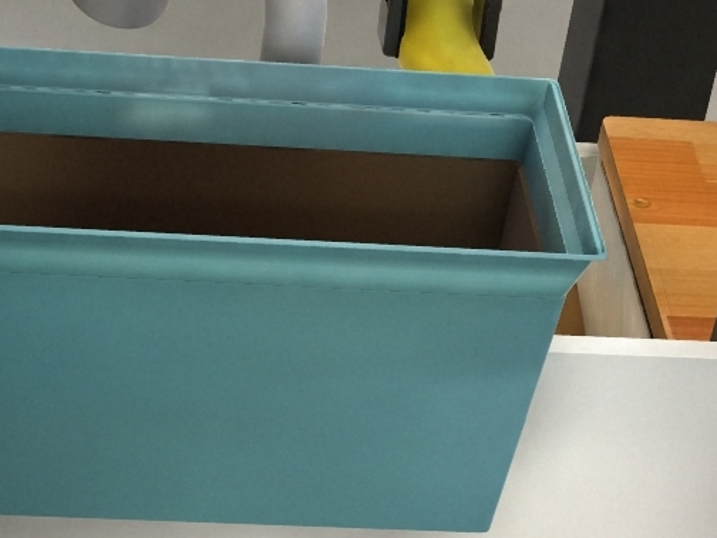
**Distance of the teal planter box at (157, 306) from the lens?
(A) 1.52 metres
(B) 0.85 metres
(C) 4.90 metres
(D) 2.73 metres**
B

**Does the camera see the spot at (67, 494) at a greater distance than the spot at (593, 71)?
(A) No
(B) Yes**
A

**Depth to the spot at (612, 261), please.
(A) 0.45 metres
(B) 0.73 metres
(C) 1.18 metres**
C

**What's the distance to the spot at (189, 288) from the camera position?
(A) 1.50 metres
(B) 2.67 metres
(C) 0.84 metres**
C

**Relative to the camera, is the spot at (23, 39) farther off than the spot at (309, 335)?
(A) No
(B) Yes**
B

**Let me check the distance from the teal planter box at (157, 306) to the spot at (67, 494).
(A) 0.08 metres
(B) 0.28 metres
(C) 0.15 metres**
A

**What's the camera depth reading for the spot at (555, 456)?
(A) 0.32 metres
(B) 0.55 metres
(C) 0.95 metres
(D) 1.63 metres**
C

